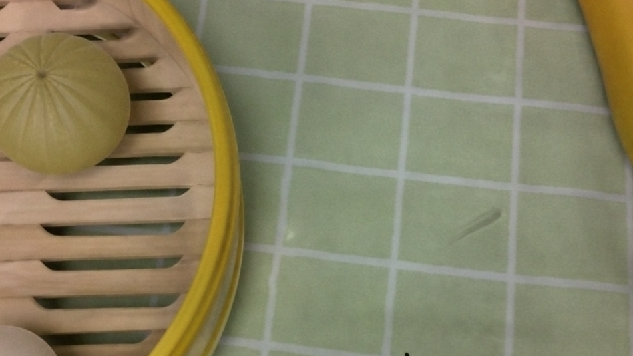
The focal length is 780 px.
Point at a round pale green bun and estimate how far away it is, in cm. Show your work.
Pixel: (73, 118)
Edges: (21, 41), (90, 166)
Size in pixels = sqrt((90 - 21)^2 + (166 - 41)^2) = 143 px
Real size: about 5.0 cm
Depth = focal length * real size / size in pixels = 780 * 5.0 / 143 = 27.3 cm
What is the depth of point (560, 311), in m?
0.310
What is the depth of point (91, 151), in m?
0.277
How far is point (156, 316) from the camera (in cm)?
28.5
